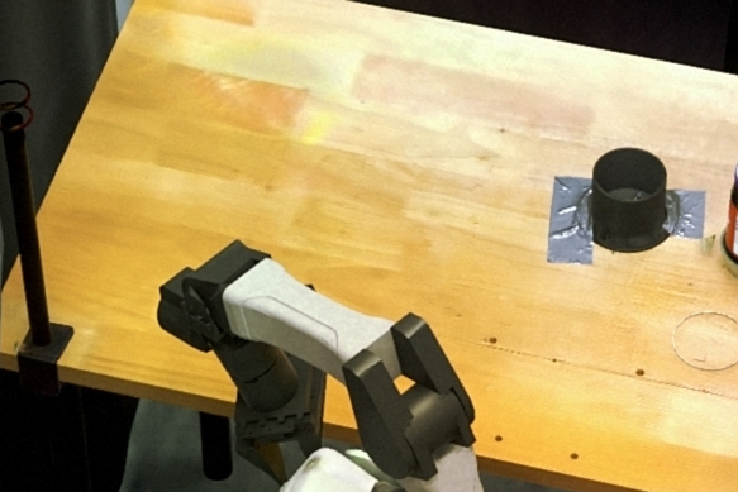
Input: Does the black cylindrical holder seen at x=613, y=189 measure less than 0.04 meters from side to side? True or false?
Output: False.
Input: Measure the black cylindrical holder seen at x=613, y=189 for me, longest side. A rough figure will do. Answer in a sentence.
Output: I make the black cylindrical holder seen at x=613, y=189 about 0.1 meters.
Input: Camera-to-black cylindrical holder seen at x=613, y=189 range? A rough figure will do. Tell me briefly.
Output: Looks like 4.2 meters.
